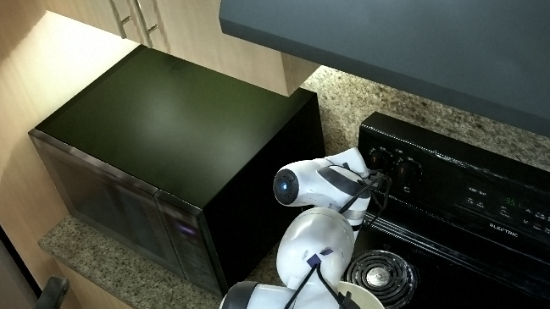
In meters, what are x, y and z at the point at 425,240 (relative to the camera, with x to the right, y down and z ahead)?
(0.365, 0.208, 1.784)

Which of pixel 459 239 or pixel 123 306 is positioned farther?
pixel 123 306

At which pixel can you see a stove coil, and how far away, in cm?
(380, 281), 171.5 cm

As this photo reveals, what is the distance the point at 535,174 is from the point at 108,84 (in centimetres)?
111.5

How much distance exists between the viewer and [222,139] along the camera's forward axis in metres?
1.746

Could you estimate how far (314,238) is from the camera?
1.066 meters

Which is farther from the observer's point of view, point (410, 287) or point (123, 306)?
point (123, 306)

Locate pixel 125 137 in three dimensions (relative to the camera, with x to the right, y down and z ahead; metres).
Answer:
(-0.369, -0.042, 1.805)

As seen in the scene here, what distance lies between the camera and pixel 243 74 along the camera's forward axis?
1.484m

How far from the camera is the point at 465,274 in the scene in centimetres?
170.9

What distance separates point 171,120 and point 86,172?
244 millimetres

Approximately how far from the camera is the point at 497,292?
5.451ft

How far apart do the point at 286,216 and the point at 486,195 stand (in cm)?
54.1

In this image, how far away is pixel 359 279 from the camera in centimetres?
172.7

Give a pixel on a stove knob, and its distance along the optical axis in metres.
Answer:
[406,172], 1.636 metres

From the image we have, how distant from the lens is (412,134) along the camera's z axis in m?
1.659

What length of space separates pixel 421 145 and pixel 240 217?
0.452 meters

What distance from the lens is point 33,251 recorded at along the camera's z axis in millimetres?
2074

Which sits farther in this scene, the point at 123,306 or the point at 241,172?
the point at 123,306
